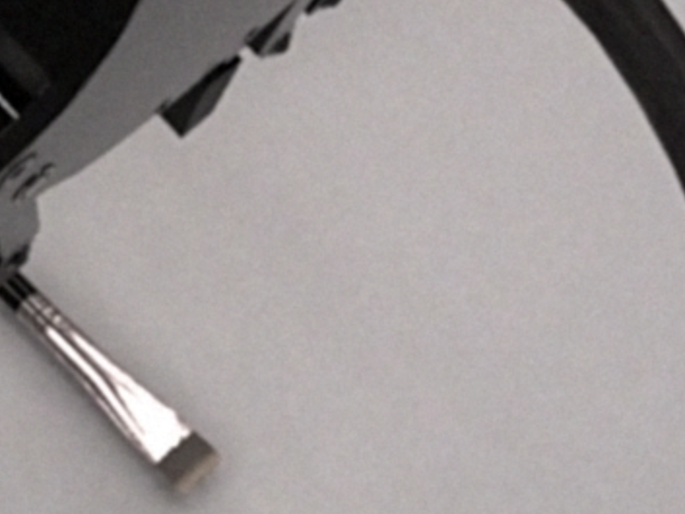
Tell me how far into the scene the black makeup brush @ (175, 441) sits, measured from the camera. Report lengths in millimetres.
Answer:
305
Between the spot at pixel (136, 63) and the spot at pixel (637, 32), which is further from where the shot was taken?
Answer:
spot at pixel (136, 63)
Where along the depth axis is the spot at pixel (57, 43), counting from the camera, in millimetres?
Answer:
157
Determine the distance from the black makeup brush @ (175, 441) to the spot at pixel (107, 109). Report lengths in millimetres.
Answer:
141
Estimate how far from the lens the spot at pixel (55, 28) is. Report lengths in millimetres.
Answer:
156
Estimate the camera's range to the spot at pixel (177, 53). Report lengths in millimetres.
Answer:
177
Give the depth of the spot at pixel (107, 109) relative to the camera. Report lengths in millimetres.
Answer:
173
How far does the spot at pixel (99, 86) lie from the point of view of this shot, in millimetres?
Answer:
162
